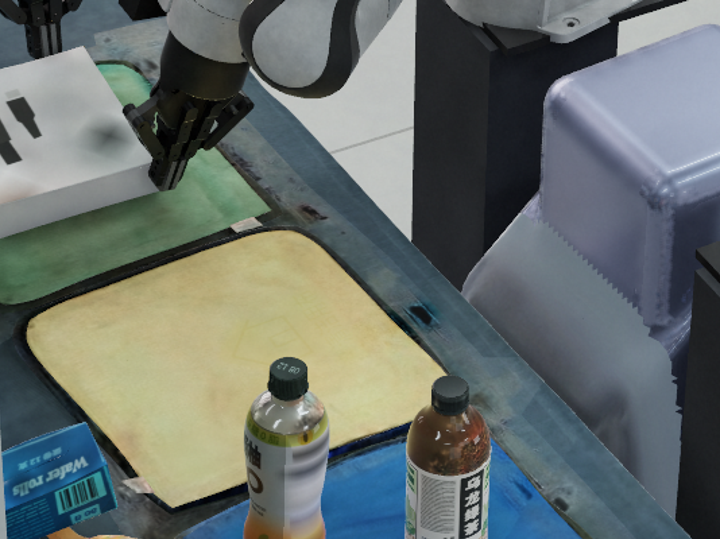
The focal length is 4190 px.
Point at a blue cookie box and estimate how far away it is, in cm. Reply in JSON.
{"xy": [33, 472], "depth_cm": 329.8}
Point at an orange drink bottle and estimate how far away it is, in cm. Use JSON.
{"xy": [286, 518], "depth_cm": 326.4}
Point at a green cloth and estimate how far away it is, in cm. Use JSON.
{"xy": [35, 280], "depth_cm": 359.4}
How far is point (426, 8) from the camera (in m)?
3.97
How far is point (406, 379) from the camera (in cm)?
352.1
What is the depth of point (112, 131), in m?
3.69
